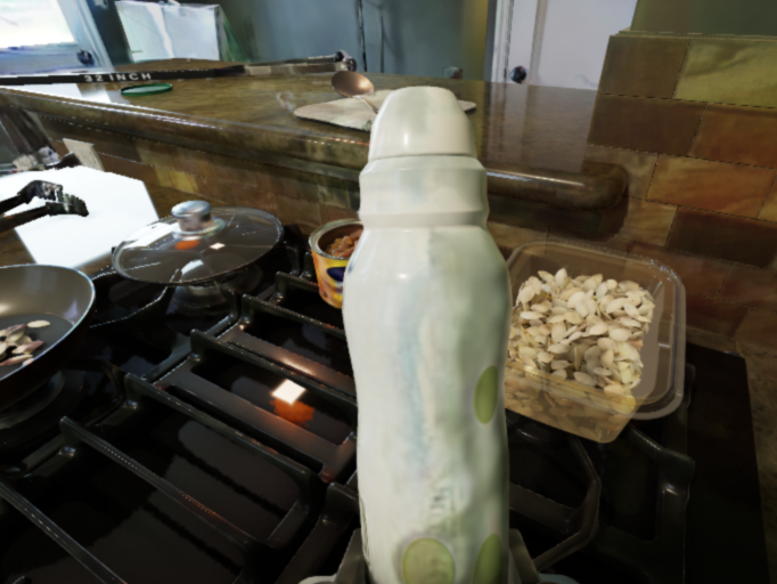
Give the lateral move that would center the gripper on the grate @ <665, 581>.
right by 14.3 cm

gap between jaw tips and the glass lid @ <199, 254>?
~43.2 cm

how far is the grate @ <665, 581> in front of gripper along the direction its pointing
~9.7 cm

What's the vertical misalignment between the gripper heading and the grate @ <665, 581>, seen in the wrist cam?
down by 7.1 cm

